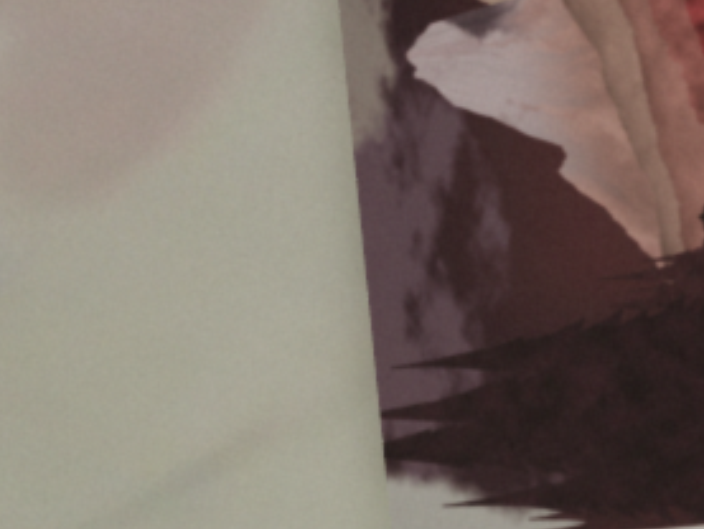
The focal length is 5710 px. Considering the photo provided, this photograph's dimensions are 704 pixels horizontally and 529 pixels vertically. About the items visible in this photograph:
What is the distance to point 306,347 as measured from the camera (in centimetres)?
94.9

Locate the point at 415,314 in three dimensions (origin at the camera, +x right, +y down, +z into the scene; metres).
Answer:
(0.011, 0.008, 0.948)

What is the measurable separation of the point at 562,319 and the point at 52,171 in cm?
9.3

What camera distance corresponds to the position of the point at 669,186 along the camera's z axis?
960mm

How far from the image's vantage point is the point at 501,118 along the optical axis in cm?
97.0

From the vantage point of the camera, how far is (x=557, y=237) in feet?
3.135

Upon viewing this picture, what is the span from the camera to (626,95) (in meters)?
0.971

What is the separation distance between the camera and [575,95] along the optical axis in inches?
38.26

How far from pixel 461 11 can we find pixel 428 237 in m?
0.047

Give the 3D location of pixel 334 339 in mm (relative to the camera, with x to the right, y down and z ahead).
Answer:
(-3, 12, 949)

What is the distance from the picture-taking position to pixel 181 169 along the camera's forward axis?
970 mm

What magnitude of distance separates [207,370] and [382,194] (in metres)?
0.044

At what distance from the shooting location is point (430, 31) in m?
0.981

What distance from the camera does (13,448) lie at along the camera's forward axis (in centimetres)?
94.0

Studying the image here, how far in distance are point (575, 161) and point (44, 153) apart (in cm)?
9.1

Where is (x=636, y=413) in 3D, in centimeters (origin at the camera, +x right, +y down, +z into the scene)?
(4.7, 2.4, 93.5)
